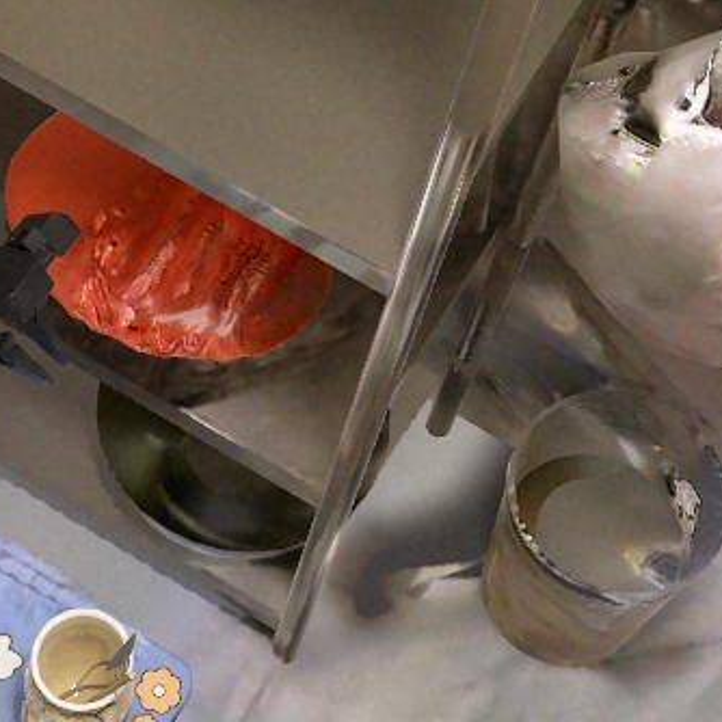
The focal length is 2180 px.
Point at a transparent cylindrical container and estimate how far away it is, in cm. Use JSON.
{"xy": [602, 493], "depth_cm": 246.9}
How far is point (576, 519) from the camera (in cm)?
245.2
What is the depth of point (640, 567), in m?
2.432
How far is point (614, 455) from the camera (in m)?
2.497
